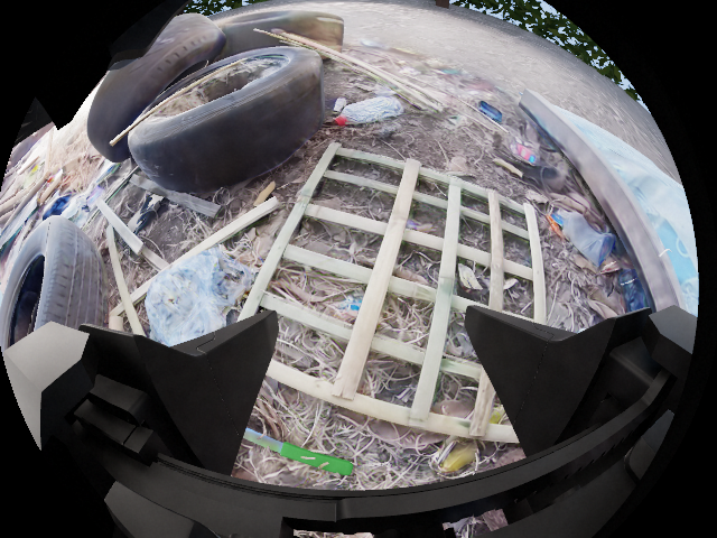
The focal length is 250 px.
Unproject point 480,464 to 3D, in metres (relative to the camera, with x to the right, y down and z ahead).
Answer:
(0.186, 0.299, 0.273)

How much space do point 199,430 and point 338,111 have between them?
0.763m

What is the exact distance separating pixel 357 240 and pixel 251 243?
203 millimetres

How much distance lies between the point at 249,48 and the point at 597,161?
1.062 metres

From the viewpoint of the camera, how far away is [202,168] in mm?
433

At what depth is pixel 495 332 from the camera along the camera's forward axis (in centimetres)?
8.3

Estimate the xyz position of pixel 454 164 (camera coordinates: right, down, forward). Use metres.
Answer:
(0.246, -0.269, 0.579)

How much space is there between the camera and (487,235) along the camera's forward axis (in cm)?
47.2

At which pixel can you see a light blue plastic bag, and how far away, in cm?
(189, 311), 38.5 cm

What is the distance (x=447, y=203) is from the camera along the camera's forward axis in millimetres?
483

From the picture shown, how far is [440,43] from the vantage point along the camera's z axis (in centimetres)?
107.1

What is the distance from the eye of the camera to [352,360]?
1.097ft

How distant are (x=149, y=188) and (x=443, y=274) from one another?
79.3 centimetres

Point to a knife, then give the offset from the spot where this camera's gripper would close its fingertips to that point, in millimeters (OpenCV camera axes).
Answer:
(343,470), offset (-28, 256, 164)

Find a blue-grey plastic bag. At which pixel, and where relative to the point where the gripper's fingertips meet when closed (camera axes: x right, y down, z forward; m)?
[577,233], offset (0.530, -0.110, 0.342)

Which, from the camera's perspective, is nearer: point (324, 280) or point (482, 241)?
point (324, 280)

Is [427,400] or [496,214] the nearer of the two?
[427,400]

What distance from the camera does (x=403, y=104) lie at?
682 millimetres

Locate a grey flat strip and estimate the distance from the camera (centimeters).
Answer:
(189,201), 49.9 centimeters

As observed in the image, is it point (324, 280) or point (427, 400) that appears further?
point (324, 280)

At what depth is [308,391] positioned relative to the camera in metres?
0.320

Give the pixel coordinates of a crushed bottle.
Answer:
(380, 103)
